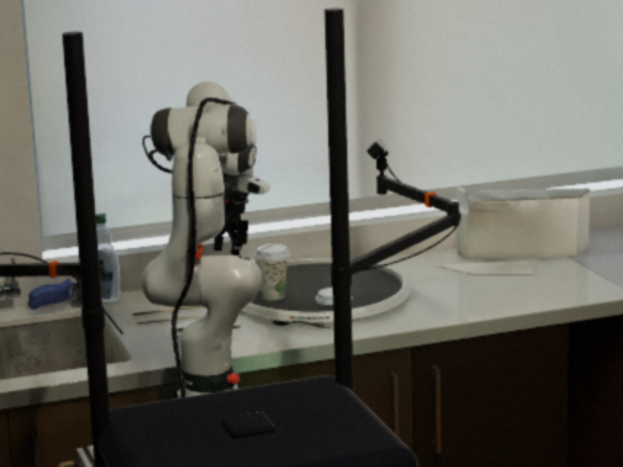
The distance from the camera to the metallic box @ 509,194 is 14 feet.
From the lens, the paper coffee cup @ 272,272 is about 13 feet away.
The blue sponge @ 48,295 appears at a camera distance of 13 feet.
